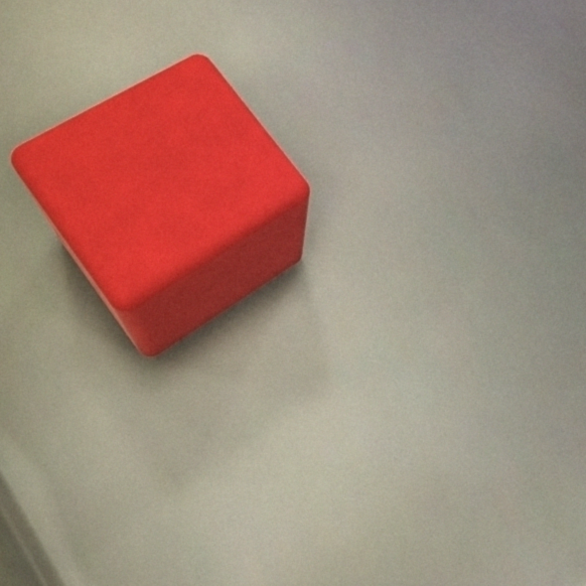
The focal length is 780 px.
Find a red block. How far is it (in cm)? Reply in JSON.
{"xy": [193, 222], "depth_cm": 13.3}
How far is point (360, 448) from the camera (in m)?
0.161
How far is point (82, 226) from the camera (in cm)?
13.0
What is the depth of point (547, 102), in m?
0.199
